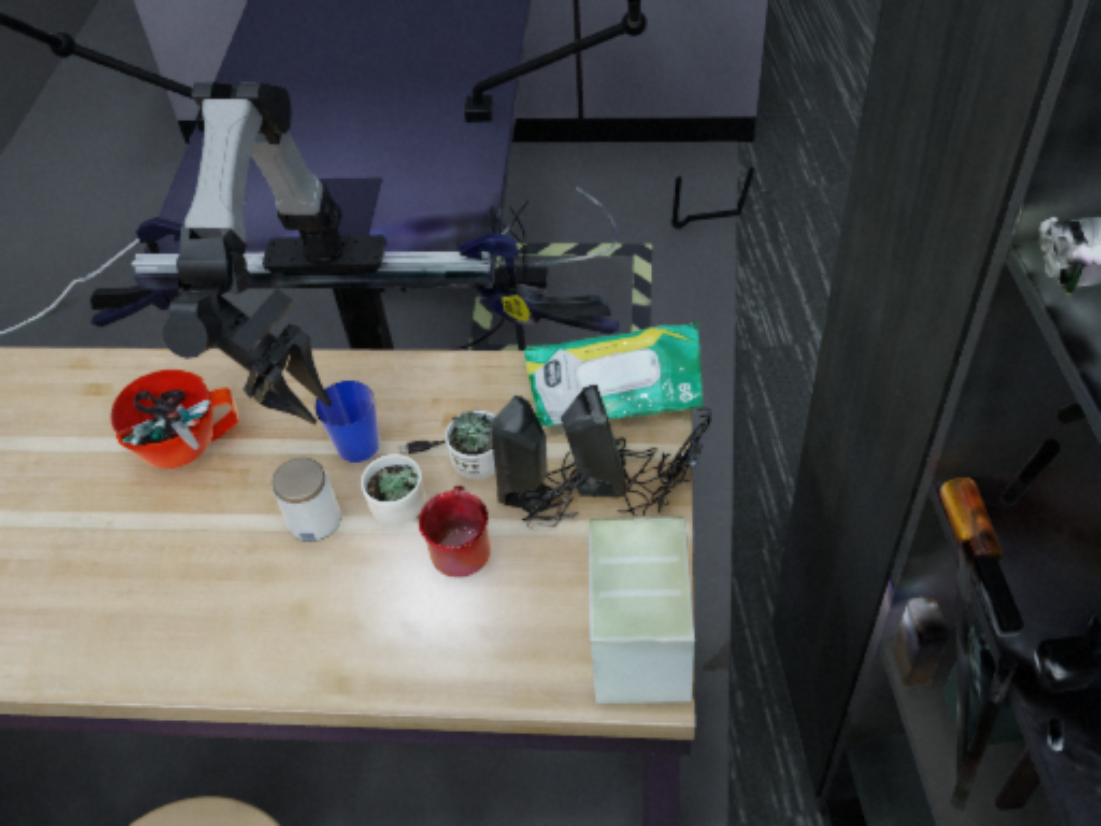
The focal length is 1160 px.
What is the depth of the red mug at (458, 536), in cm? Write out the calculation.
True size ≈ 11.2 cm
Edge pixels: (442, 493), (473, 574)
Size in the image = √((473 - 442)² + (574 - 493)²) = 87 px
Distance = focal length · true size / size in the image = 1160 · 11.2 / 87 = 149.3 cm
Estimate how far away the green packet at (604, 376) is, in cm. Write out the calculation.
True size ≈ 24.5 cm
Edge pixels: (531, 386), (700, 365)
Size in the image = √((700 - 531)² + (386 - 365)²) = 170 px
Distance = focal length · true size / size in the image = 1160 · 24.5 / 170 = 167.2 cm
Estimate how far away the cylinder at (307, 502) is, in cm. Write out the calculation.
True size ≈ 11.7 cm
Edge pixels: (291, 460), (322, 539)
Size in the image = √((322 - 291)² + (539 - 460)²) = 85 px
Distance = focal length · true size / size in the image = 1160 · 11.7 / 85 = 159.7 cm
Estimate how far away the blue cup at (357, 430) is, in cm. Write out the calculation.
True size ≈ 11.7 cm
Edge pixels: (334, 383), (371, 457)
Size in the image = √((371 - 334)² + (457 - 383)²) = 83 px
Distance = focal length · true size / size in the image = 1160 · 11.7 / 83 = 163.5 cm
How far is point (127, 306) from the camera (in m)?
2.11
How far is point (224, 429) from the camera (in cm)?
167.4
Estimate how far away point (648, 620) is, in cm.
127.2
